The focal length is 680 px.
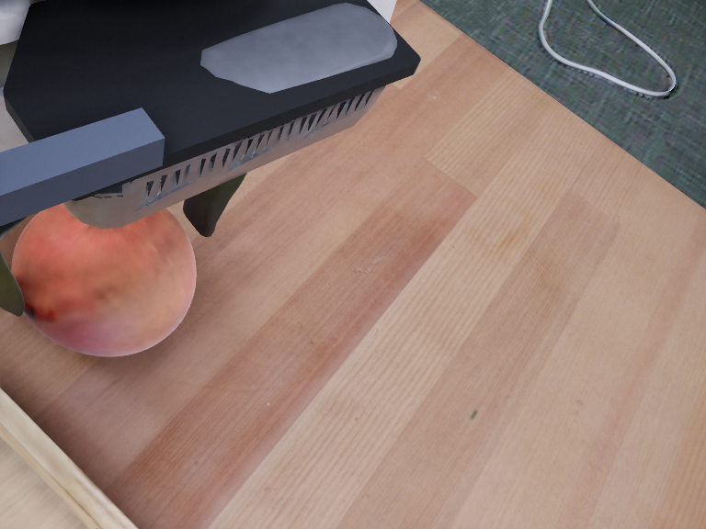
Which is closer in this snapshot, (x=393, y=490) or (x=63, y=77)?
(x=63, y=77)

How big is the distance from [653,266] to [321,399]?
0.254 m

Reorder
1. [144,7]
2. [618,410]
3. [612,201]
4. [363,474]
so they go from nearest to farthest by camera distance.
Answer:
[144,7] < [363,474] < [618,410] < [612,201]

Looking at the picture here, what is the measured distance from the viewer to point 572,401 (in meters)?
0.377

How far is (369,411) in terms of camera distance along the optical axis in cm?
33.8

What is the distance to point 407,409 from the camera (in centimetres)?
34.5

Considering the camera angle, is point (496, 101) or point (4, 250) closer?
point (4, 250)

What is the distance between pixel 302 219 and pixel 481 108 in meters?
0.175

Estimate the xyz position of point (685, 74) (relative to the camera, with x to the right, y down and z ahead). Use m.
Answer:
(0.733, -0.419, 1.490)

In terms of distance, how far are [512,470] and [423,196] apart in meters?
0.171

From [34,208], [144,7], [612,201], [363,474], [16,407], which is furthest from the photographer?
[612,201]

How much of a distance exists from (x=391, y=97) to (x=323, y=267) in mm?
150

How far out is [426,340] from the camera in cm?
36.9

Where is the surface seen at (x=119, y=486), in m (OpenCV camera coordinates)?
(-0.099, 0.095, 0.288)

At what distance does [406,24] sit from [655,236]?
0.776 ft

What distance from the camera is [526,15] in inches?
56.17

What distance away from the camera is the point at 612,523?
34.6 centimetres

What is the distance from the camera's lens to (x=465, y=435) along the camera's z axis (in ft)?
1.139

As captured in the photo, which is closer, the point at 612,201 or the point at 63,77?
the point at 63,77

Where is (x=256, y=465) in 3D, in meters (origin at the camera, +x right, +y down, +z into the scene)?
(-0.044, 0.092, 0.309)

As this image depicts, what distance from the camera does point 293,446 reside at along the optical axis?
318mm

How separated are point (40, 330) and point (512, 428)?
0.235 meters

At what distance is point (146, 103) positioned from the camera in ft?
0.436
